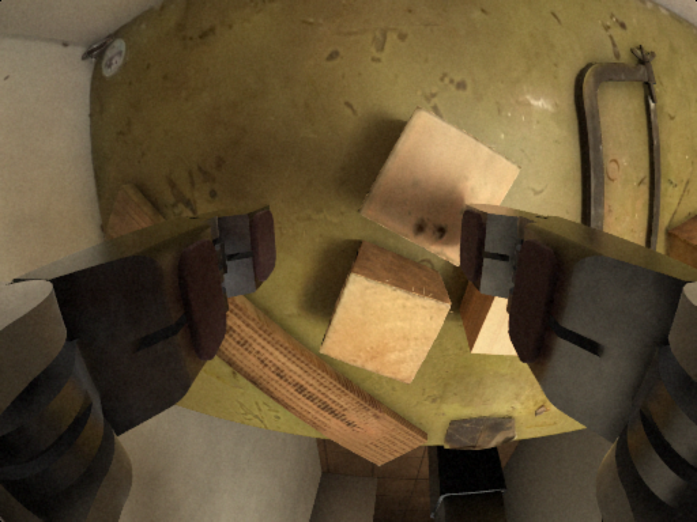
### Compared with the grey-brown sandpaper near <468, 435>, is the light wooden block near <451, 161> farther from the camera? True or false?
false

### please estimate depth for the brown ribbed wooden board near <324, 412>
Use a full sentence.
The brown ribbed wooden board near <324, 412> appears at a camera distance of 334 mm.

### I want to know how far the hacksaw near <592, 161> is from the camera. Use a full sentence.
The hacksaw near <592, 161> lies at roughly 198 mm from the camera.

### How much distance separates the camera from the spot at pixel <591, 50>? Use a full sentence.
Judging by eye, the spot at pixel <591, 50> is 169 mm from the camera.

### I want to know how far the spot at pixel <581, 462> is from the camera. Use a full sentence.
The camera's distance to the spot at pixel <581, 462> comes out to 763 mm.

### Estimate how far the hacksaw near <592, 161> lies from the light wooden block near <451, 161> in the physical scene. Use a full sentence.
Taking depth into account, the light wooden block near <451, 161> and the hacksaw near <592, 161> are 168 mm apart.

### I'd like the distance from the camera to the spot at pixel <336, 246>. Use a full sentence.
The spot at pixel <336, 246> appears at a camera distance of 277 mm.

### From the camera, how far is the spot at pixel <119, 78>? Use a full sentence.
The range from the camera to the spot at pixel <119, 78> is 242 mm.

